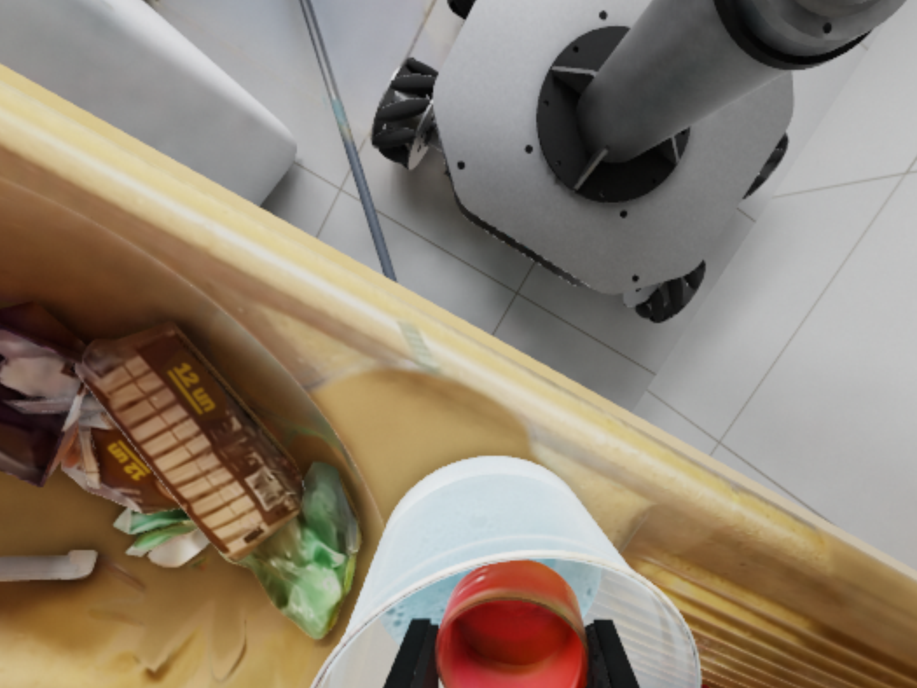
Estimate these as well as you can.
(1) For the next grasp on the green plastic bag at (290, 557), shift left or shift right?
Solution: left
(2) The hose at (68, 564): left or right of the hand?
Solution: left
(3) Which way is the green plastic strip at (179, 529), left or right of the gripper jaws?
Solution: left
(4) Along the line the hand is pointing, how far ahead of the fingertips does the green plastic bag at (290, 557) lie, in mm?
Solution: 156 mm
